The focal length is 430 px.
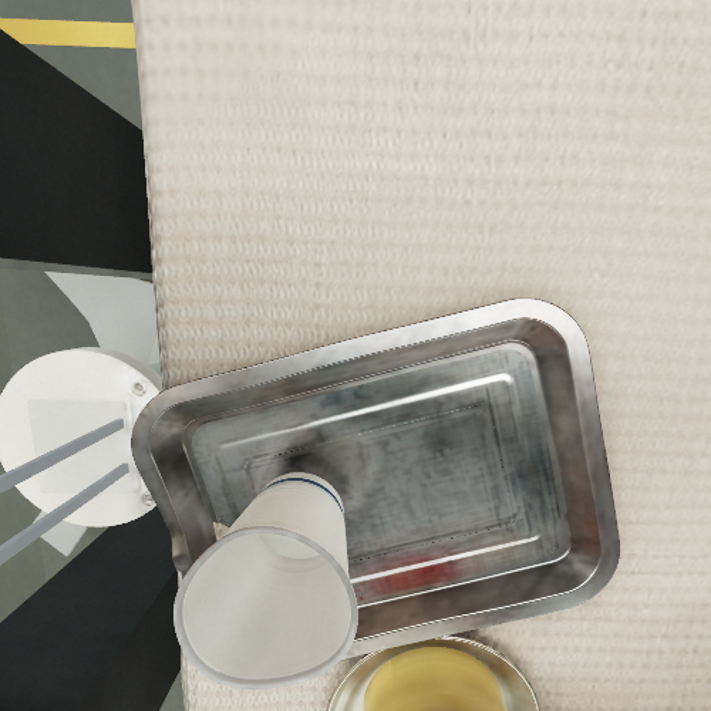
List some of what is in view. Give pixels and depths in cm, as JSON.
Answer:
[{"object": "tray", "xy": [452, 491], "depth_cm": 25.2}, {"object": "yellow tape", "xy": [414, 676], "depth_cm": 24.6}, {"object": "white cup", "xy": [285, 543], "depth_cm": 25.2}]

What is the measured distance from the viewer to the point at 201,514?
257 millimetres

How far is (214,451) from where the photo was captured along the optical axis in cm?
25.5

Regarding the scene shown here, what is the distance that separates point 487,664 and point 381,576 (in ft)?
0.31

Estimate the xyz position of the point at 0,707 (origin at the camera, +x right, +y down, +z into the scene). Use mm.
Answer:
(-293, 293, 354)

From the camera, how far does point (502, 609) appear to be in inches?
9.69

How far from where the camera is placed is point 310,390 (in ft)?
0.81

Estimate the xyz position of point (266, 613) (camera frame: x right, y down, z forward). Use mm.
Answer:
(-44, 132, 213)

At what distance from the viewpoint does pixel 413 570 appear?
0.26m

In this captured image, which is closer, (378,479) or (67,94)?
(378,479)

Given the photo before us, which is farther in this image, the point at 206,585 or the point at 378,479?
the point at 378,479

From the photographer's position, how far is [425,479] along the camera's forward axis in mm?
252

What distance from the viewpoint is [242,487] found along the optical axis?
0.26m

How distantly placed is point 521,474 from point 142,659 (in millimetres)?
464

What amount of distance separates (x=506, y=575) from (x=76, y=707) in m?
0.37

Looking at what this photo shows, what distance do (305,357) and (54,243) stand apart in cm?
23.6

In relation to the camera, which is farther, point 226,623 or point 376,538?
point 376,538

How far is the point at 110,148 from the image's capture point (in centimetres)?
40.4
